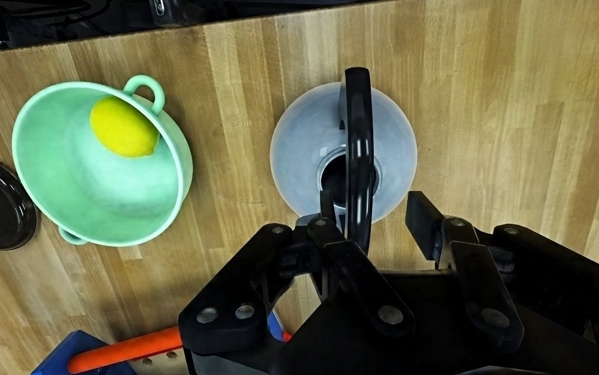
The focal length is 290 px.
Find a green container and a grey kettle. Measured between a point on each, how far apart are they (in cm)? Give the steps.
Green container: pixel (152, 188), depth ≈ 32.0 cm
Grey kettle: pixel (355, 157), depth ≈ 15.8 cm
Offset in the image plane ≈ 19.6 cm
Depth offset = 32.0 − 15.8 = 16.2 cm
Total distance = √(offset in the image plane² + depth offset²) = √(19.6² + 16.2²) = 25.4 cm
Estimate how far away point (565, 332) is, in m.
0.073
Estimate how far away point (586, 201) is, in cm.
30.8
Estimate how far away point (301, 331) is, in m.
0.076
